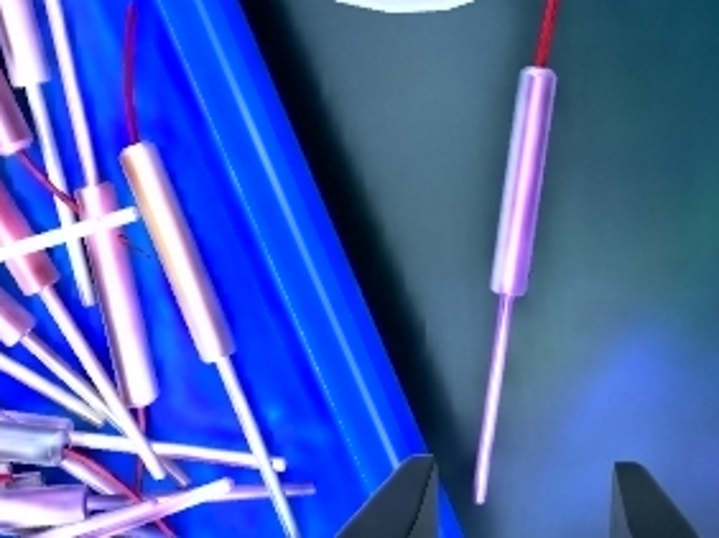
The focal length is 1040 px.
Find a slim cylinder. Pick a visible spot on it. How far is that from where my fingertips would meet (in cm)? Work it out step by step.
Where the fingertips would meet: at (524, 503), depth ≈ 11.4 cm
Slim cylinder: at (523, 118), depth ≈ 16.1 cm
Ahead = object depth − fingertip depth = 16.1 − 11.4 = 4.7 cm
Right of the fingertips ≈ 0.2 cm
Down from the fingertips ≈ -4.4 cm
Straight-line distance = √(ahead² + right² + down²) = √(4.7² + 0.2² + (-4.4)²) = 6.4 cm
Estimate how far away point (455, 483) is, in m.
0.177
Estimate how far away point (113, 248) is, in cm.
16.4
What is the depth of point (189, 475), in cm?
17.4
